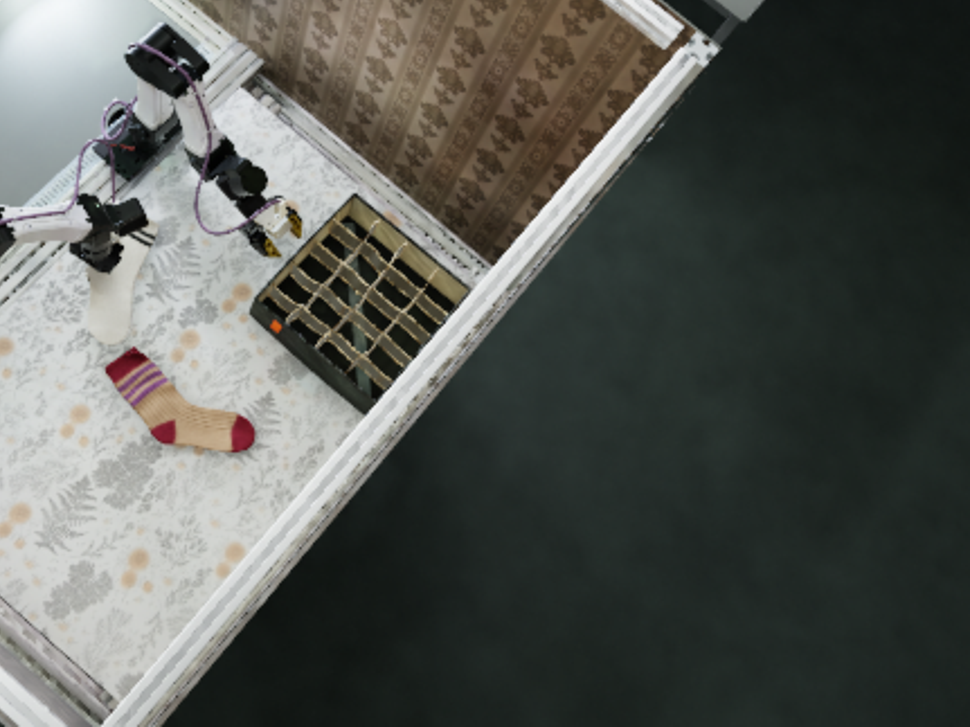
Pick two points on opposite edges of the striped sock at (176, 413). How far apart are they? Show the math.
Physical size ~ 30.4 cm
Endpoints: (103, 368), (234, 449)
Apparent size = sqrt((234 - 103)**2 + (449 - 368)**2) = 154 px
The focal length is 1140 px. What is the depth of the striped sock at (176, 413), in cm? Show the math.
Distance from the camera = focal length * physical size / apparent size = 1140 * 30.4 / 154 = 225.0 cm
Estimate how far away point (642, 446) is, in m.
3.237
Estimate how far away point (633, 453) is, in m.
3.226
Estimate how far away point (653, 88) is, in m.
1.566
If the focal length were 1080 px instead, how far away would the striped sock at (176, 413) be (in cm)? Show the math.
Distance from the camera = focal length * physical size / apparent size = 1080 * 30.4 / 154 = 213.2 cm
